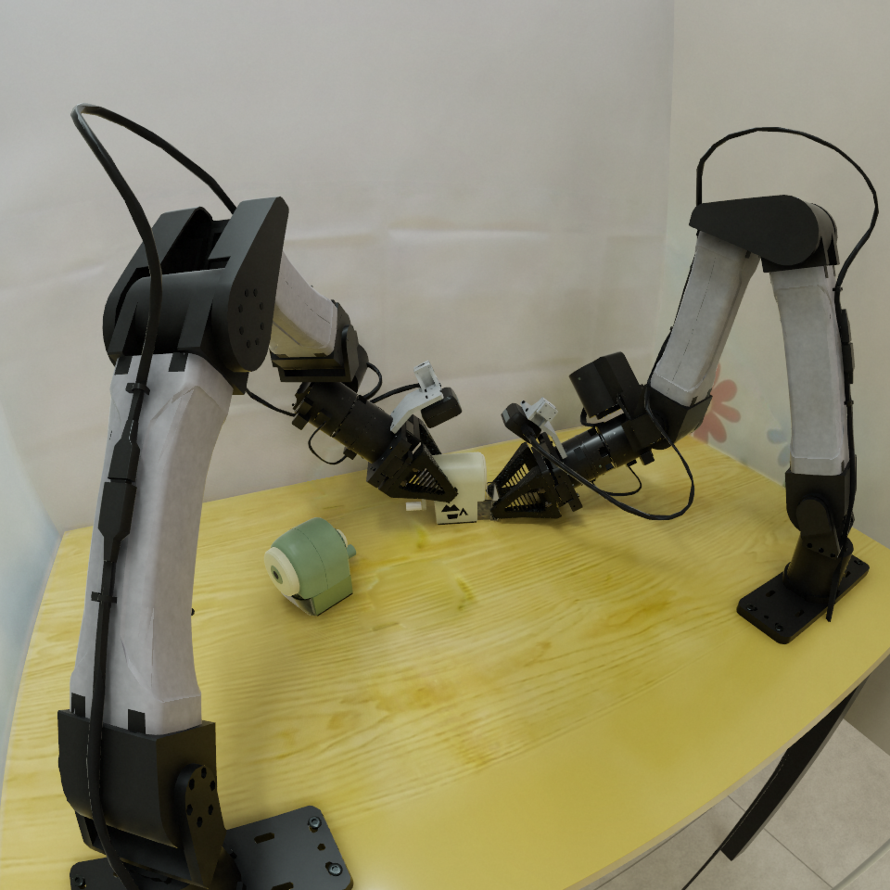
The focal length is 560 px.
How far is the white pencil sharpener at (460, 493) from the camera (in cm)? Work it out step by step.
True size ≈ 8.5 cm
Opposite edges: (459, 453), (461, 523)
Size in pixels = √((461 - 459)² + (523 - 453)²) = 70 px
Distance = focal length × true size / size in pixels = 560 × 8.5 / 70 = 68.0 cm
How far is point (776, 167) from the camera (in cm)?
65.2
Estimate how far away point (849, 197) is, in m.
0.568
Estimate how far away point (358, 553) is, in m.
0.592
